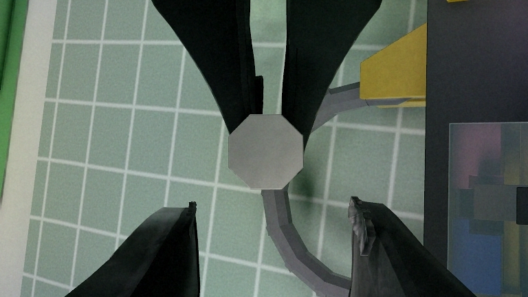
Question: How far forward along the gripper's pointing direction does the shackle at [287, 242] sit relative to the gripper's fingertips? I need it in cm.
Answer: Approx. 16.4 centimeters

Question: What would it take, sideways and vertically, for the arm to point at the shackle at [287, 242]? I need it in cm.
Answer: Right by 1.1 centimeters / down by 13.1 centimeters

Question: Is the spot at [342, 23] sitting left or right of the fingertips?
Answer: Right

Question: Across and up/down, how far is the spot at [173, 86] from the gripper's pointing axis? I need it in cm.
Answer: Left by 6.7 centimeters / down by 8.7 centimeters

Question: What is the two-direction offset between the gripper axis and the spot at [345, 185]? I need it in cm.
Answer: Right by 4.7 centimeters / down by 11.6 centimeters

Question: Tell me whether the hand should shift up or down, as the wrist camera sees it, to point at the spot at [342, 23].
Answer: Up

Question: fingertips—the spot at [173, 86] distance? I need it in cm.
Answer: Approx. 30.7 centimeters

